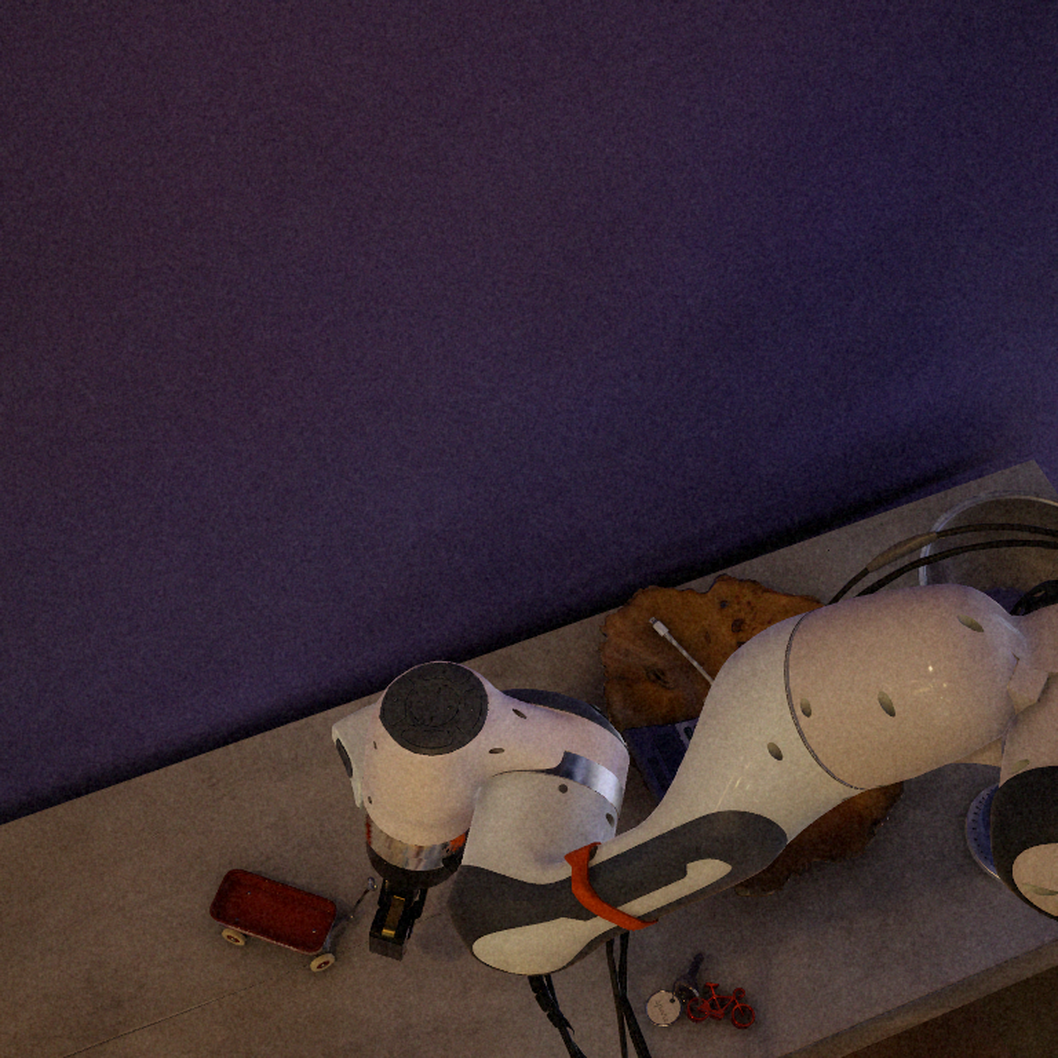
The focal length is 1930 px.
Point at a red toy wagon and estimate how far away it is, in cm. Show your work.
Position in the image: (299, 933)
Endpoints: (210, 915), (345, 924)
Size in pixels = sqrt((345 - 210)^2 + (924 - 915)^2) = 135 px
Actual size ≈ 11.2 cm
Depth = focal length * actual size / size in pixels = 1930 * 11.2 / 135 = 160.1 cm
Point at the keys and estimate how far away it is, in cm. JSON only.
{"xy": [660, 1011], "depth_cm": 158.8}
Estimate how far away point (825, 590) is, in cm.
182.8
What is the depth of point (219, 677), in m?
1.652
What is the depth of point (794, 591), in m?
1.827
